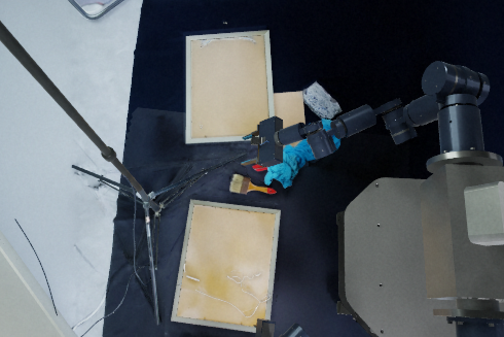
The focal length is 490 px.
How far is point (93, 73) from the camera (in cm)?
235.0
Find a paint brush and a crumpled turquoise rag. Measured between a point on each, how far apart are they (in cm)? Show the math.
Paint brush: at (237, 187), depth ≈ 210.6 cm
Crumpled turquoise rag: at (289, 169), depth ≈ 210.8 cm
Difference across the image ≈ 24.0 cm
Depth difference = 210.8 - 210.6 = 0.2 cm
Distance = sqrt(difference across the image^2 + depth difference^2) = sqrt(24.0^2 + 0.2^2) = 24.0 cm
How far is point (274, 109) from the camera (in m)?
2.229
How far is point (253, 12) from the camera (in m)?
2.435
